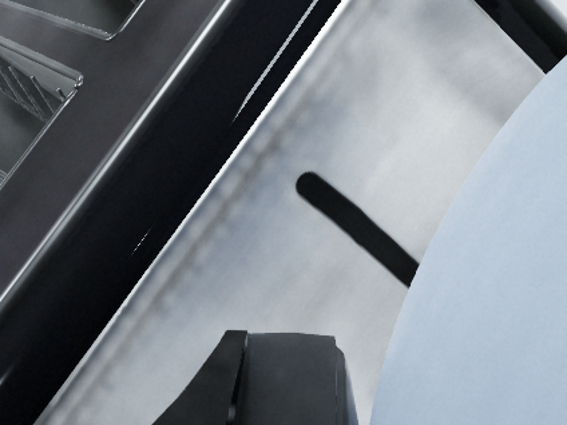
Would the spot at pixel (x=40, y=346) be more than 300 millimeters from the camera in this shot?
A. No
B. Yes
A
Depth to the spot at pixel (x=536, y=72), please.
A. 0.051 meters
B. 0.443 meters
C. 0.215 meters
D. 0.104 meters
C
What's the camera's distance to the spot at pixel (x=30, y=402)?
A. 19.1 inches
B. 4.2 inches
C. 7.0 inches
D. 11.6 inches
C
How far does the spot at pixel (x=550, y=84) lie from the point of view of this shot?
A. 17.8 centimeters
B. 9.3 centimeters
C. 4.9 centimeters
B
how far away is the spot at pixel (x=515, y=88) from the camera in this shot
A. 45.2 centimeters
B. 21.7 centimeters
B
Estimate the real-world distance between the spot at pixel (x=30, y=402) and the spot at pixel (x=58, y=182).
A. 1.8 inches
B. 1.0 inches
A
